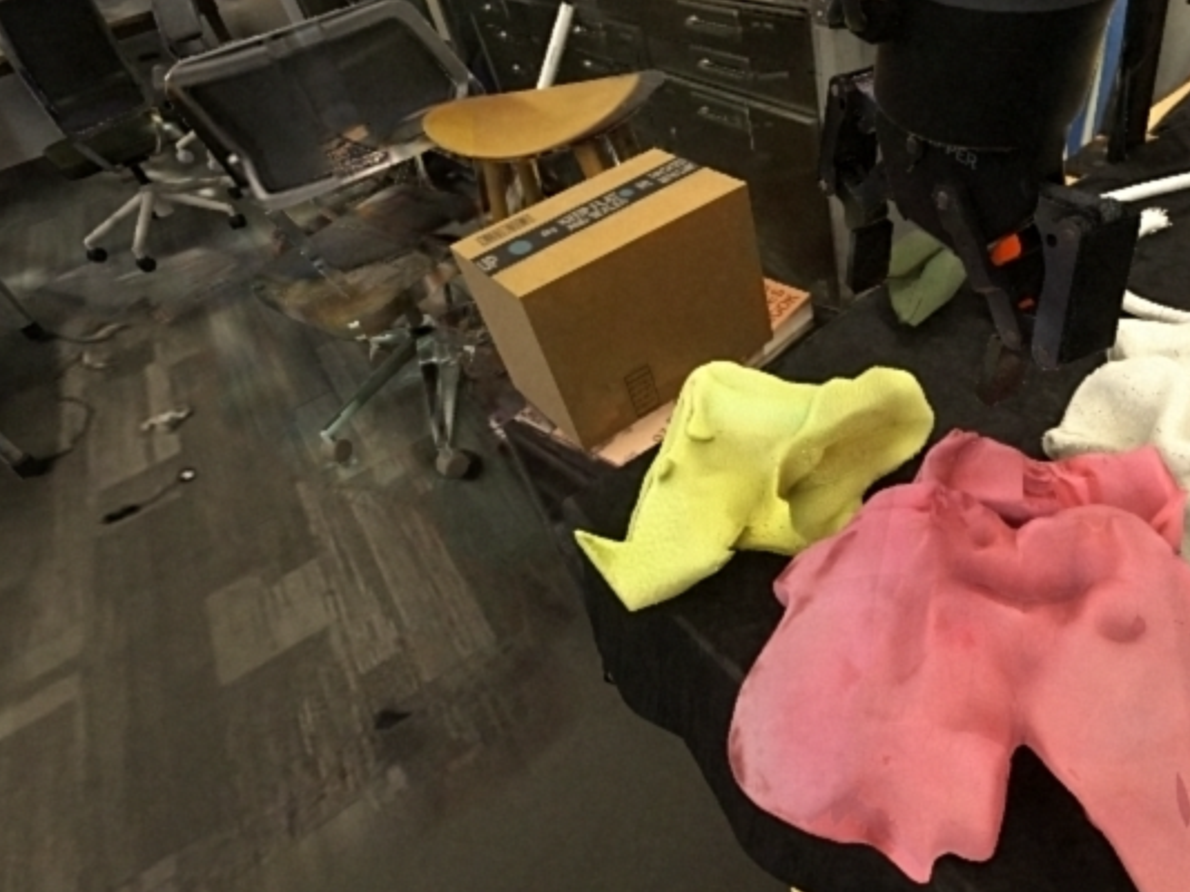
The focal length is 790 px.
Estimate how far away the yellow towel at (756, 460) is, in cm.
46.4
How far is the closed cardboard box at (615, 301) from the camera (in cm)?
109.2
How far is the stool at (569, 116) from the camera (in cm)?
142.0
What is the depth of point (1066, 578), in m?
0.386
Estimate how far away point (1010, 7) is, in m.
0.229
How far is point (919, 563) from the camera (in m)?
0.377
